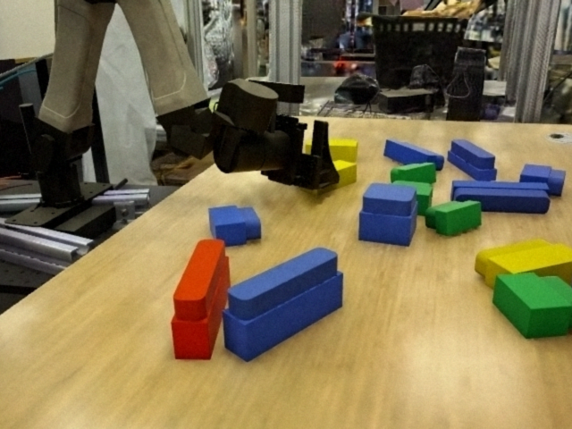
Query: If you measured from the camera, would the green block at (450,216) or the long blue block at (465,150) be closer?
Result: In this photo, of the green block at (450,216) and the long blue block at (465,150), the one closer to the camera is the green block.
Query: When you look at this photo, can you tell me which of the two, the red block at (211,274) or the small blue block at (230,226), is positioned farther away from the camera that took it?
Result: Between the red block at (211,274) and the small blue block at (230,226), the one lying at greater depth is the small blue block.
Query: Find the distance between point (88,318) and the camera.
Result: The distance from the camera to point (88,318) comes out to 0.531 meters.
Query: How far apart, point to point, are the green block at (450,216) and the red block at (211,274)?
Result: distance from the green block at (450,216) to the red block at (211,274) is roughly 0.343 meters
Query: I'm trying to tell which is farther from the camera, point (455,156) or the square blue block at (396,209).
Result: Of point (455,156) and the square blue block at (396,209), the camera is farther from point (455,156).
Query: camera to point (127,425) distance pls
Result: The camera is separated from point (127,425) by 0.395 meters.
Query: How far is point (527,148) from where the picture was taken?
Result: The distance from the camera to point (527,148) is 1.079 meters.
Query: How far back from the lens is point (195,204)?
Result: The distance from the camera to point (195,204) is 0.828 meters.
